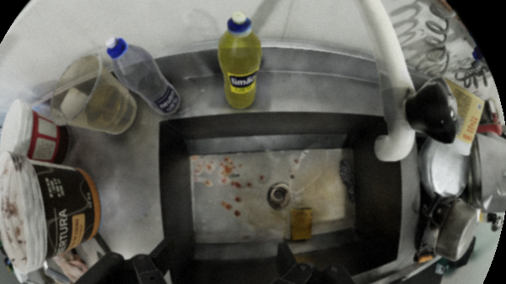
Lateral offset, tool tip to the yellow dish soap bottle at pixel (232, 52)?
0.002 m right
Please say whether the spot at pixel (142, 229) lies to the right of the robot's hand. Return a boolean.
false
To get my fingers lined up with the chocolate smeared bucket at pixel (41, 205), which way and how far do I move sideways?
0.310 m left
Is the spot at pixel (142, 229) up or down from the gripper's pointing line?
down
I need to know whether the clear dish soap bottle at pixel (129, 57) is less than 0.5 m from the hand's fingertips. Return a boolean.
true
